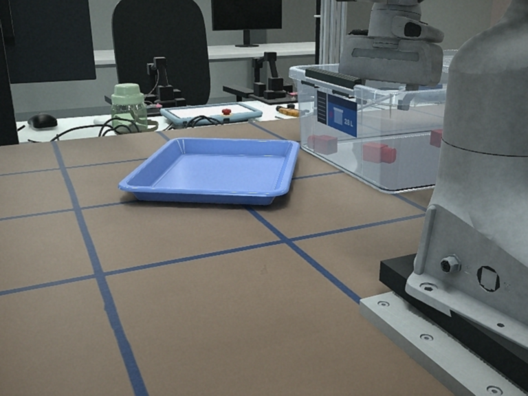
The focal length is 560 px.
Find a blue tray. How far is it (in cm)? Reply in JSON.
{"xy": [235, 170], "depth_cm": 104.1}
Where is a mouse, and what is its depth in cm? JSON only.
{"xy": [47, 118], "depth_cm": 175.0}
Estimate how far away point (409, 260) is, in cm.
59.6
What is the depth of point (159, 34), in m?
2.69
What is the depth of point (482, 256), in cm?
49.0
